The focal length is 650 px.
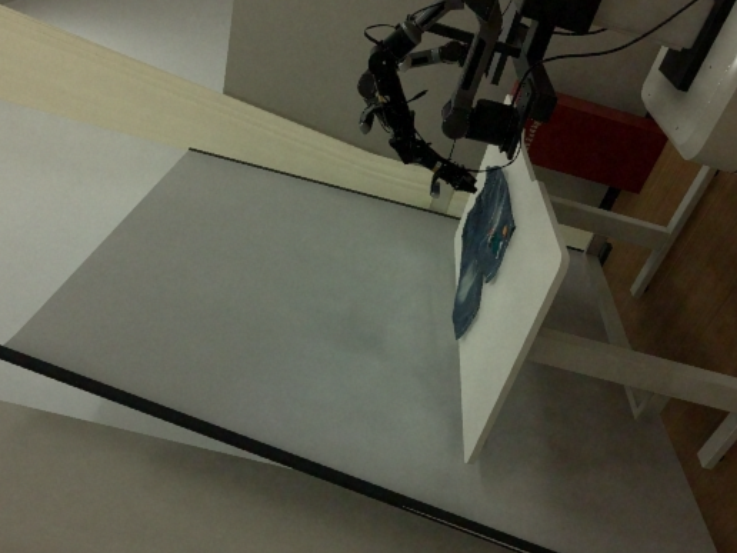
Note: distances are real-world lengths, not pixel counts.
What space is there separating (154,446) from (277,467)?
1.005ft

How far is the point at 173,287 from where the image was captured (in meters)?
1.958

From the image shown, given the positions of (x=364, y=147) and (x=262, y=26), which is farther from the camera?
(x=364, y=147)

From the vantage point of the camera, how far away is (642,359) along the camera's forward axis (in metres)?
1.610

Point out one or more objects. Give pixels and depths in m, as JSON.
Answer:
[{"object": "blue denim pants", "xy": [490, 216], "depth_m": 2.005}]

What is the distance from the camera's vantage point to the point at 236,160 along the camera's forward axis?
109.82 inches

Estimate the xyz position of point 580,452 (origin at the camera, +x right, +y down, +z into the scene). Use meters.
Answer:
(0.589, 0.487, 1.783)

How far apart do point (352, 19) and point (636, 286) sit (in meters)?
1.549

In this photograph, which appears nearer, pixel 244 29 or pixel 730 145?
pixel 730 145

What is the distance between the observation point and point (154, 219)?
225.3cm

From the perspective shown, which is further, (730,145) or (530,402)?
(530,402)

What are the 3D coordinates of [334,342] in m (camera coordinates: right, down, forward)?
(-0.099, 0.195, 1.928)

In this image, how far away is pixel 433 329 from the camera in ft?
6.919

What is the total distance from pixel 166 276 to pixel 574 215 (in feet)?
4.578

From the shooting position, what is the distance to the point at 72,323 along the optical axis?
1.725 metres

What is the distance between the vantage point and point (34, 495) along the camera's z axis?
1429mm

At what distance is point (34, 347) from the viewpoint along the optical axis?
1.616m

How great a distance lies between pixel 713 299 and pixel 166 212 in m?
1.834
